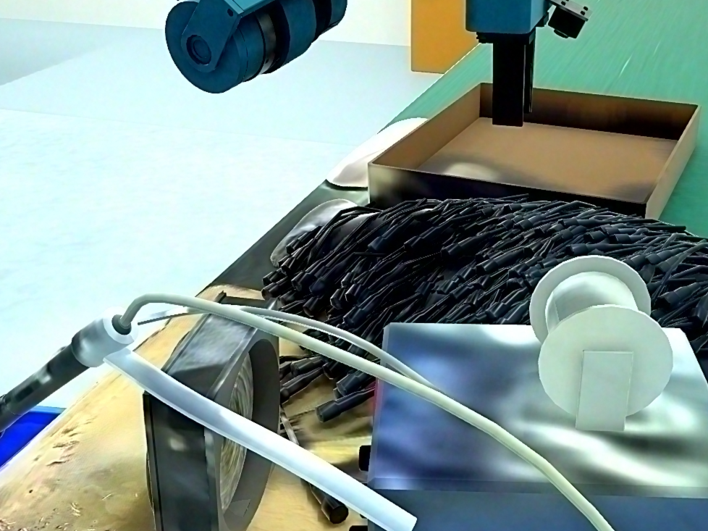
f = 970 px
Operator: How far back from the lens is the soldering iron at x=115, y=340? Give it in centimeters.
Robot: about 42.0 cm
Operator: Find the distance between the tube at x=367, y=346 and the camera. Give it in centimeters.
Robot: about 42.0 cm
Operator: Which has the larger depth value, the spot at pixel x=119, y=350 or the spot at pixel x=412, y=307?
Robot: the spot at pixel x=412, y=307
Operator: Please report the distance between the lens and the spot at pixel x=577, y=400. Give it in centimeters.
Robot: about 42.9 cm
Operator: what's the real distance the soldering iron at x=115, y=340 to the tube at x=367, y=346
Give it in centimeters.
Robot: about 10.8 cm
Operator: Let me know the depth of the spot at pixel x=478, y=105. Give it in centimeters.
Robot: about 125.9 cm
